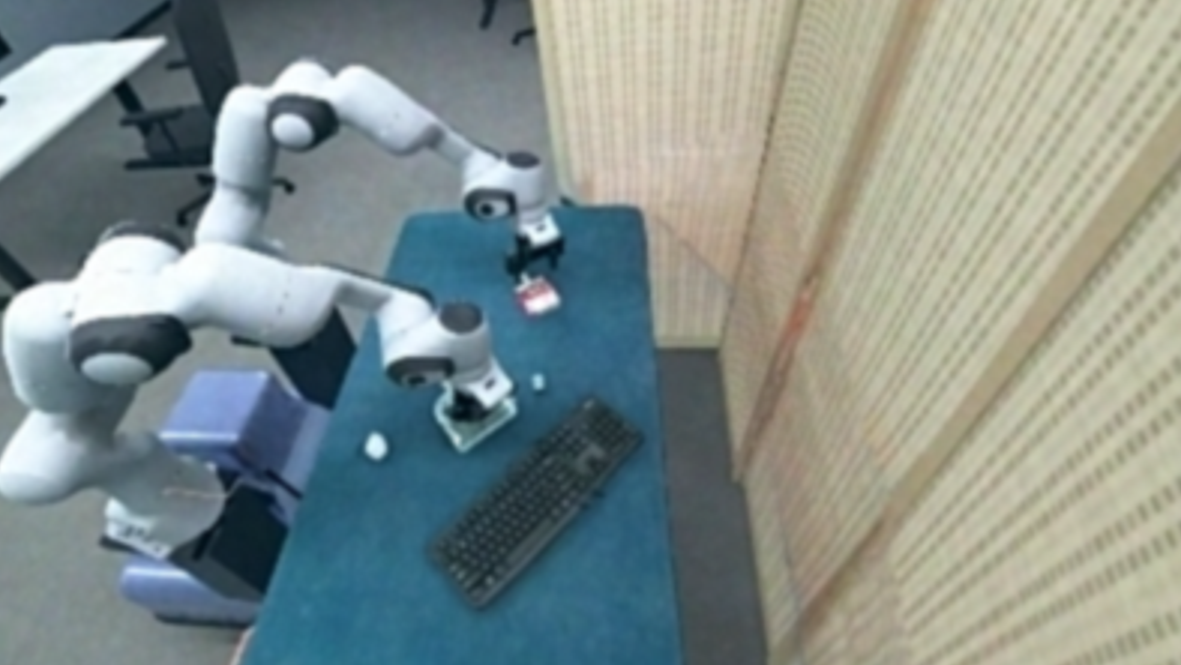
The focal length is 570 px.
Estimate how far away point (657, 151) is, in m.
1.560
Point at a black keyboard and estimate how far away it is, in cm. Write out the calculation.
Location: (562, 462)
Edges: (450, 583), (622, 416)
Size in pixels = √((622 − 450)² + (583 − 416)²) = 240 px
Real size ≈ 44.2 cm
Distance = focal length × real size ÷ size in pixels = 570 × 44.2 ÷ 240 = 105.0 cm
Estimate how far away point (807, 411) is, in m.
1.197
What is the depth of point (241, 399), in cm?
127.2
